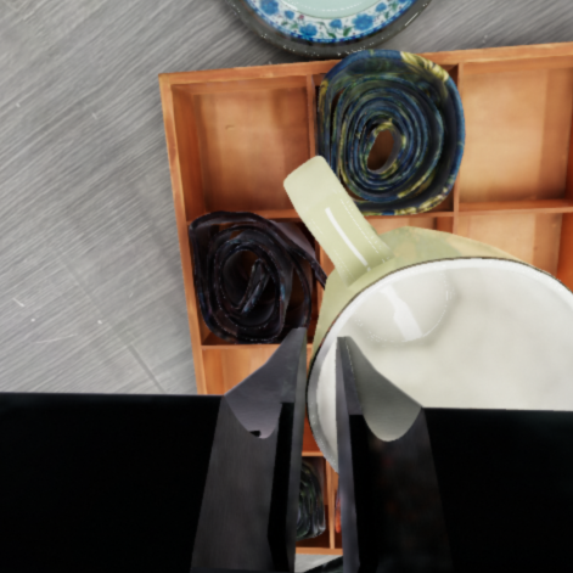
Input: Camera distance of the black rolled cloth at (215, 268)? No need to be exact.
Output: 12 inches
Input: For this photo, is the spot at pixel (183, 368) or the spot at pixel (455, 445) closer to the camera?
Output: the spot at pixel (455, 445)
Input: Tell me how far into the scene the spot at pixel (194, 45) sits, measured from the camera. No need to be exact.
Output: 12 inches
Input: Tell me if the spot at pixel (185, 17) is nearer to the camera than 20 inches. Answer yes or no.
Output: yes
